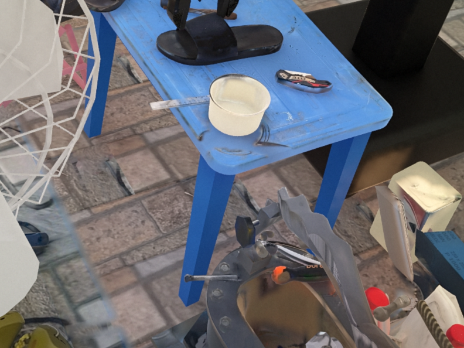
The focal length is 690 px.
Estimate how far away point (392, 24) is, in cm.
181.7
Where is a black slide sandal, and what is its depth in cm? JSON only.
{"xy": [187, 47], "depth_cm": 146.8}
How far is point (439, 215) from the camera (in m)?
1.70
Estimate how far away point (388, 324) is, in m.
1.49
